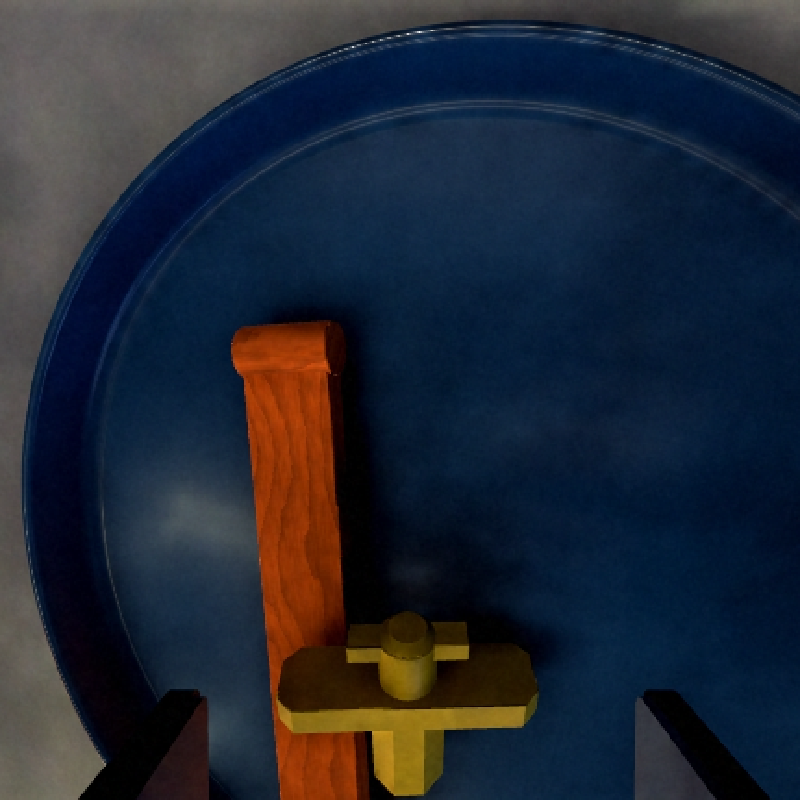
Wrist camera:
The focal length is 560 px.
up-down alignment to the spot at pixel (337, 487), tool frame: up 4.9 centimetres
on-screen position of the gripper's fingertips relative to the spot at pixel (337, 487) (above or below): below
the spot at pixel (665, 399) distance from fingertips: 9.2 centimetres
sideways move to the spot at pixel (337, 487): left 2.1 centimetres
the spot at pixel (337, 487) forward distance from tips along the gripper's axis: 2.0 centimetres
